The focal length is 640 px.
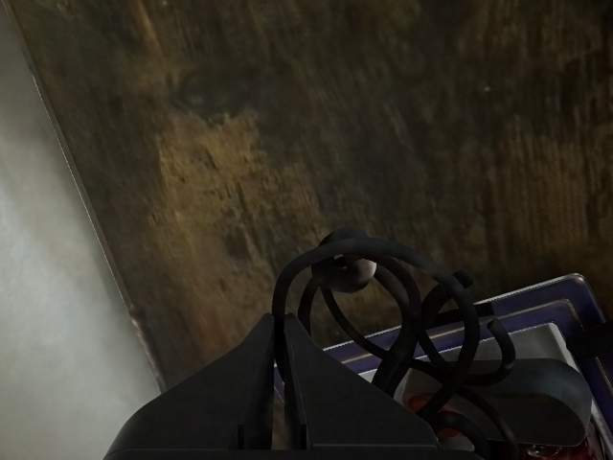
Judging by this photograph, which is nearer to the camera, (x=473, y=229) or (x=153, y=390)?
(x=473, y=229)

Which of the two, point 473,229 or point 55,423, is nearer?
point 473,229

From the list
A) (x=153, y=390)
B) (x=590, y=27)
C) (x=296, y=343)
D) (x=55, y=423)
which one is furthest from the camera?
(x=153, y=390)

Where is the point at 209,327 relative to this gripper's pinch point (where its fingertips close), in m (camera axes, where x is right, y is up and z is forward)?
(-0.049, -0.027, 0.190)

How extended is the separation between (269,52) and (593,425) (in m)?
0.23

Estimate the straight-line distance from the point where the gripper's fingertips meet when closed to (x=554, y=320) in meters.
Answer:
0.14

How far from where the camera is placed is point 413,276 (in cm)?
30.8

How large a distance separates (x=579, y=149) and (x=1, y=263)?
10.59 inches

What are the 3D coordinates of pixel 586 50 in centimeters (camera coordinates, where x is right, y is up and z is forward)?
(10.5, 6.7, 24.4)

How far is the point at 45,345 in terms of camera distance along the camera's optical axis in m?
0.33

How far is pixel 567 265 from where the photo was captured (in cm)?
27.9

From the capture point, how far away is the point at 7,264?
0.32 m

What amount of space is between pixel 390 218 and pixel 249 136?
78 mm

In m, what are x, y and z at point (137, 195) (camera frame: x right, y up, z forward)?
(-0.092, 0.019, 0.348)

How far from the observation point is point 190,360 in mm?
384

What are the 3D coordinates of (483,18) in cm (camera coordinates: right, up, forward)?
(6.9, 8.2, 25.2)

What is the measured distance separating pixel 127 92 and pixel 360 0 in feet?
0.42

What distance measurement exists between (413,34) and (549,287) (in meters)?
0.12

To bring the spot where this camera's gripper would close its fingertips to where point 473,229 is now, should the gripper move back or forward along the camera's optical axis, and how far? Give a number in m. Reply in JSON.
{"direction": "forward", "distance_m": 0.110}

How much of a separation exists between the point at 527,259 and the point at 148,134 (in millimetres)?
194

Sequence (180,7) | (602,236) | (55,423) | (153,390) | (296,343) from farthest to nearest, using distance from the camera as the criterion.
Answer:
1. (153,390)
2. (55,423)
3. (180,7)
4. (602,236)
5. (296,343)

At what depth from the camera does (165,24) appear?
0.30 metres

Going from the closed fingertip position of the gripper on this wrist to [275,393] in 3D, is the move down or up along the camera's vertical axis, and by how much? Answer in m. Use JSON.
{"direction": "down", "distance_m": 0.065}

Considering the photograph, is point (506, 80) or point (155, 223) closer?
point (506, 80)

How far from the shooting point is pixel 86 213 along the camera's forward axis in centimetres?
36.8

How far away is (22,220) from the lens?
0.33 metres

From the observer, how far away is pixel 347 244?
157mm
